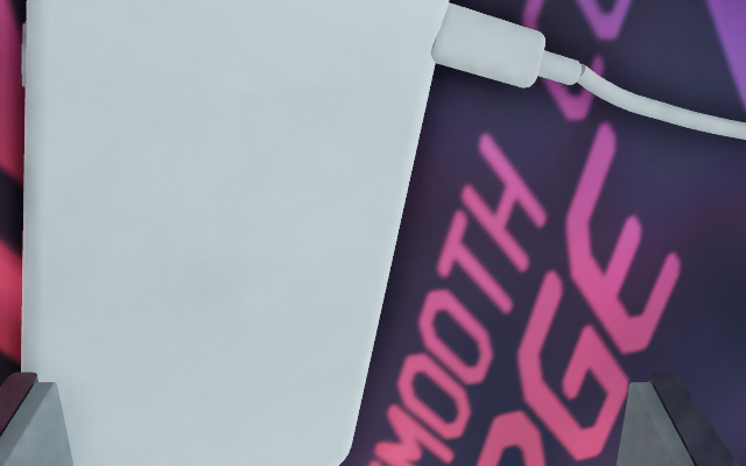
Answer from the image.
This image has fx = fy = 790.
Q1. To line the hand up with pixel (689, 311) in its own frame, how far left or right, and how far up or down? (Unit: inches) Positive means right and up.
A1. 3.5, -1.0

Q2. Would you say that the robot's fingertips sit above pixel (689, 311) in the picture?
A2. no

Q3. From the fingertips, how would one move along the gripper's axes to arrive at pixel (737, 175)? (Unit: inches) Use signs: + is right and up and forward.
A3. 3.7, 0.5, 3.1

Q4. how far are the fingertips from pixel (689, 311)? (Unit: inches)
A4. 4.7

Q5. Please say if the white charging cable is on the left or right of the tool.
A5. right

